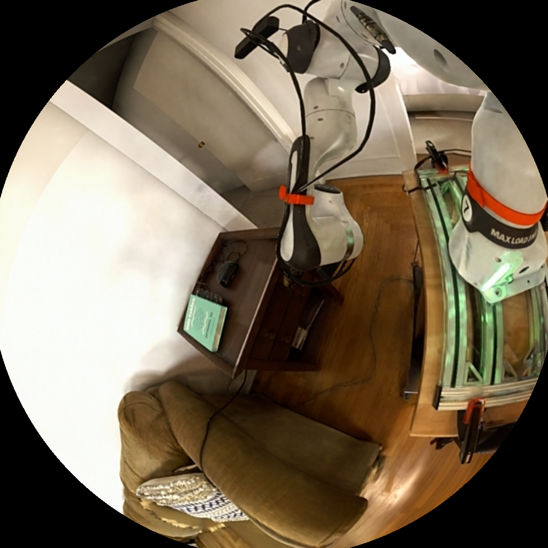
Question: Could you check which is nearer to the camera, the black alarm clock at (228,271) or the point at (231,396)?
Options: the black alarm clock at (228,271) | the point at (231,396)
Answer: the black alarm clock at (228,271)

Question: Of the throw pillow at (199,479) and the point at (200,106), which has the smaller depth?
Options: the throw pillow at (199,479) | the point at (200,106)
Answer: the throw pillow at (199,479)

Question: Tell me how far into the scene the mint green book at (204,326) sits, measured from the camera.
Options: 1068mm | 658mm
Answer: 658mm

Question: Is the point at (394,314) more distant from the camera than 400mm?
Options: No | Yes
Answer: Yes

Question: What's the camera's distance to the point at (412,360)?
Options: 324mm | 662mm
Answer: 662mm

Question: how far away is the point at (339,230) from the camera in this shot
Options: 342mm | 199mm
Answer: 342mm

